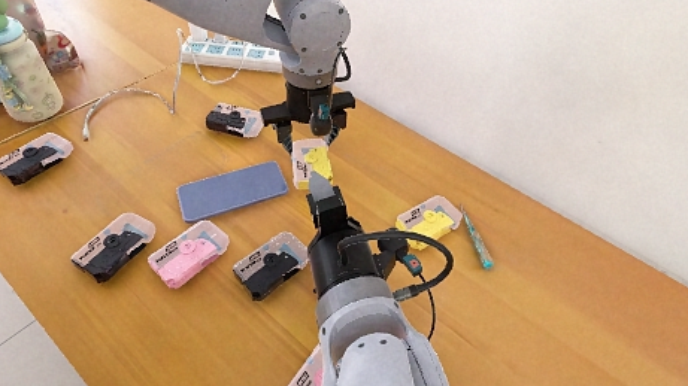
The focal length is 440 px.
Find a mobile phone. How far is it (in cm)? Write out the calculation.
Location: (232, 184)
Edges: (180, 206), (283, 176)
Span in pixels = sqrt((283 - 180)^2 + (206 - 176)^2) = 107 px
Physical span: about 15.8 cm
Distance = focal length * physical span / span in pixels = 440 * 15.8 / 107 = 65.0 cm
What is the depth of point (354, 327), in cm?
40.0
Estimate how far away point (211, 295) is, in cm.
57.9
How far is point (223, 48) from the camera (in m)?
0.933
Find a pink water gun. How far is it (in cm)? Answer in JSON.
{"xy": [191, 254], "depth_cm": 59.1}
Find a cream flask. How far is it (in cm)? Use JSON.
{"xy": [20, 78], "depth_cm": 70.6}
